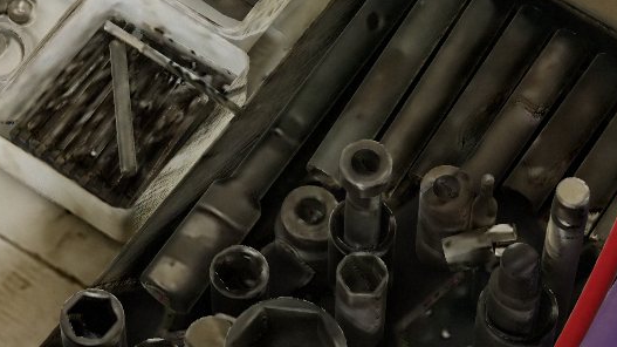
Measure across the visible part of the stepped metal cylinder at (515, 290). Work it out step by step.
Real size ~ 2.3 cm
Edges: (488, 287), (540, 294)
Size in the image = sqrt((540 - 488)**2 + (294 - 287)**2) = 52 px
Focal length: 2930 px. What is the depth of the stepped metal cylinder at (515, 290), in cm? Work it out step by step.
Depth = focal length * real size / size in the image = 2930 * 2.3 / 52 = 129.6 cm
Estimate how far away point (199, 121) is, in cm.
145.1
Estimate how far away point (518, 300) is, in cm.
130.4
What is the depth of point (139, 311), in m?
1.43
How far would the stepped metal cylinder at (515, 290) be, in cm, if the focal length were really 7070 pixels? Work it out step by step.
Depth = focal length * real size / size in the image = 7070 * 2.3 / 52 = 312.7 cm
